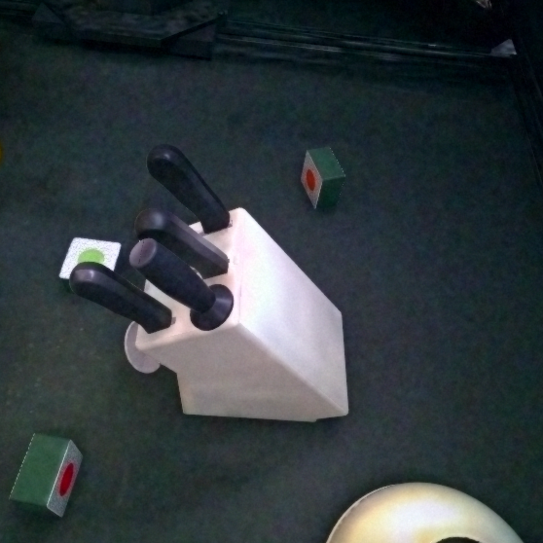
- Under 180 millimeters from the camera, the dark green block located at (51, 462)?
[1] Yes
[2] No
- 2
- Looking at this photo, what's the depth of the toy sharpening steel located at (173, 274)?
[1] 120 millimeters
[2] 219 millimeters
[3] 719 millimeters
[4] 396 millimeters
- 2
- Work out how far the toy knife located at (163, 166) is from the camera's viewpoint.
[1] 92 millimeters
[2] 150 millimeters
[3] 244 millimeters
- 3
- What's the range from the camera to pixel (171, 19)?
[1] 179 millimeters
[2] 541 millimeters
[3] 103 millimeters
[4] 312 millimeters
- 2
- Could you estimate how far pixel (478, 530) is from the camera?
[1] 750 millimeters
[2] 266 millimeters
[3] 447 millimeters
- 2
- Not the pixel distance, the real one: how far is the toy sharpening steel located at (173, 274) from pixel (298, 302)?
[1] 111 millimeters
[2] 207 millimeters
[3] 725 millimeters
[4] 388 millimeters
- 1
